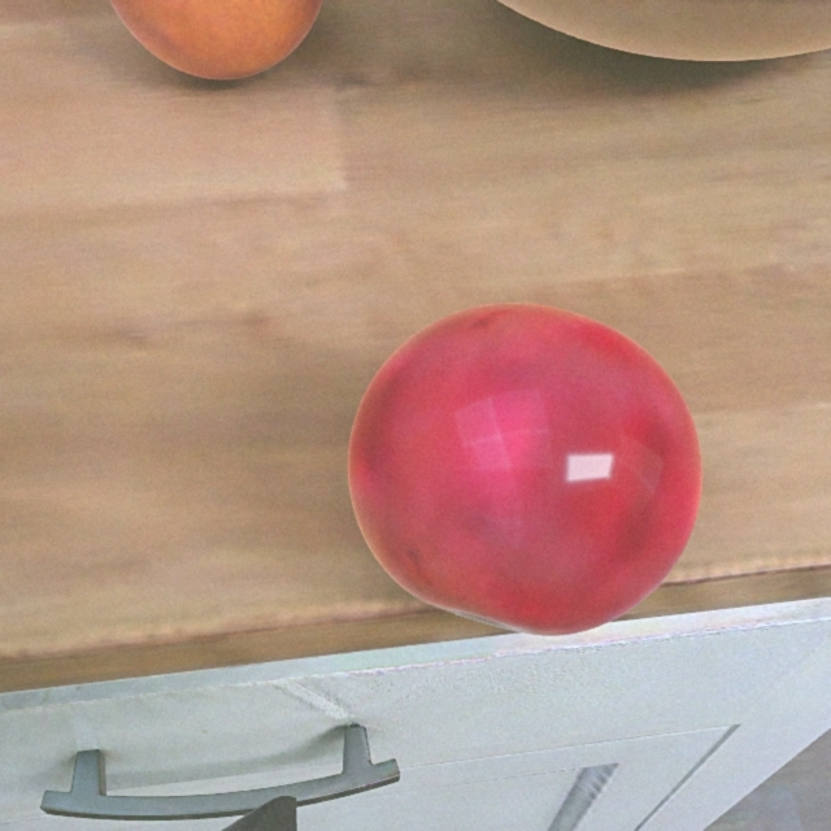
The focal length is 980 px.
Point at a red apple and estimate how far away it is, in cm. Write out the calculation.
Location: (448, 442)
Endpoints: (354, 418), (697, 515)
Span in the image = sqrt((697 - 354)**2 + (515 - 418)**2) = 356 px
Real span ~ 7.4 cm
Depth = focal length * real span / span in the image = 980 * 7.4 / 356 = 20.4 cm
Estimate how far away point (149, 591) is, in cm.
25.0
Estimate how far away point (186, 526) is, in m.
0.260
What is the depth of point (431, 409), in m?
0.192
